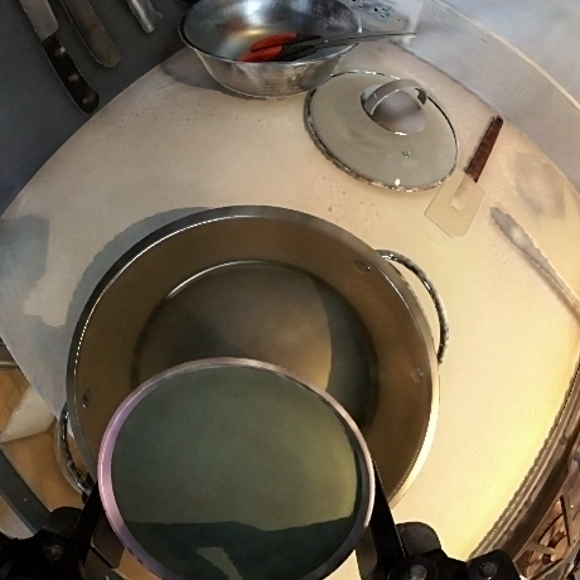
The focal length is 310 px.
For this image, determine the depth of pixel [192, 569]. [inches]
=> 2.4 inches
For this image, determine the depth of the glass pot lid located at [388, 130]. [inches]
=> 10.4 inches
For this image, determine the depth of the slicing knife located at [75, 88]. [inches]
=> 8.4 inches
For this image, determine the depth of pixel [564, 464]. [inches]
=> 7.9 inches
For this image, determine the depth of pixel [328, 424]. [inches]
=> 3.0 inches
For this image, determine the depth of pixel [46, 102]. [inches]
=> 8.3 inches
